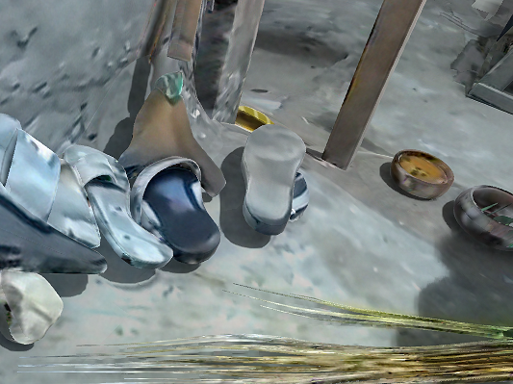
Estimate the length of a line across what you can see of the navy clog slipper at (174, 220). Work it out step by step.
Actual size ≈ 14.0 cm
Edge pixels: (155, 162), (188, 263)
Size in pixels = √((188 − 155)² + (263 − 162)²) = 106 px
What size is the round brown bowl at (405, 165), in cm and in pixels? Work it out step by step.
Actual size ≈ 11.1 cm
Edge pixels: (392, 160), (449, 188)
Size in pixels = √((449 − 392)² + (188 − 160)²) = 64 px
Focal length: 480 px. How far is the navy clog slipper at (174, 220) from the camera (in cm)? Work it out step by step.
Distance from the camera = focal length × actual size ÷ size in pixels = 480 × 14.0 ÷ 106 = 63.4 cm
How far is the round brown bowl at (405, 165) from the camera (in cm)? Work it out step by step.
Distance from the camera = focal length × actual size ÷ size in pixels = 480 × 11.1 ÷ 64 = 83.2 cm
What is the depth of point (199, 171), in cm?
65.3
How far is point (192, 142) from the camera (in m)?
0.67
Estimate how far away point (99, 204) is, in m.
0.57
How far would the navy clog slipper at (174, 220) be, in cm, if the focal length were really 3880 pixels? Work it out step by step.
Distance from the camera = focal length × actual size ÷ size in pixels = 3880 × 14.0 ÷ 106 = 512.5 cm
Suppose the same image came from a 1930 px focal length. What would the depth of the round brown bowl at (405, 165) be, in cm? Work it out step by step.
Distance from the camera = focal length × actual size ÷ size in pixels = 1930 × 11.1 ÷ 64 = 334.7 cm
